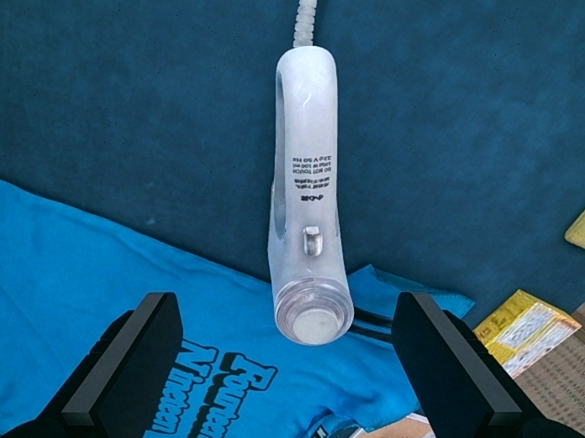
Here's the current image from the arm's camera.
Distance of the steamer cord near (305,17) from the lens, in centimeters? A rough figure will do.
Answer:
16 centimeters
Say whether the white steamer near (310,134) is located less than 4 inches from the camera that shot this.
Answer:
no
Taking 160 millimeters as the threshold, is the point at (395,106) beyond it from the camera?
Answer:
yes
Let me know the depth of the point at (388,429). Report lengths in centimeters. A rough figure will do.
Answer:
39 centimeters
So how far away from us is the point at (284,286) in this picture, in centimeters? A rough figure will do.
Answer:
18 centimeters
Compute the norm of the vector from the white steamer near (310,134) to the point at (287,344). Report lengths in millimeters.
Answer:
270 millimeters
